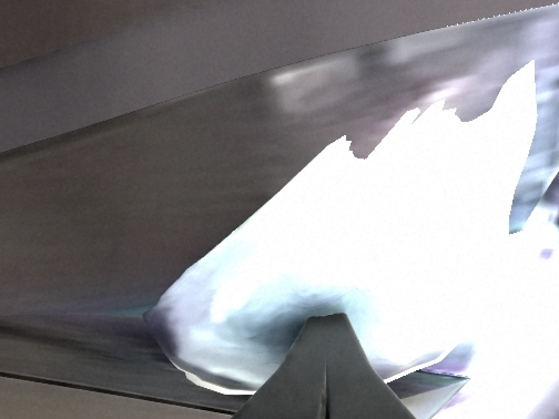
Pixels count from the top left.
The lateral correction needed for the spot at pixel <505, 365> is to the right.
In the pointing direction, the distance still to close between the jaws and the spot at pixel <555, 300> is 1.1 cm.
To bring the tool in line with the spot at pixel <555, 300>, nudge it right.
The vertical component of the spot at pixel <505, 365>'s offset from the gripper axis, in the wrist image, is 3.6 cm down.
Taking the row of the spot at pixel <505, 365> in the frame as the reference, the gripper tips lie above it.
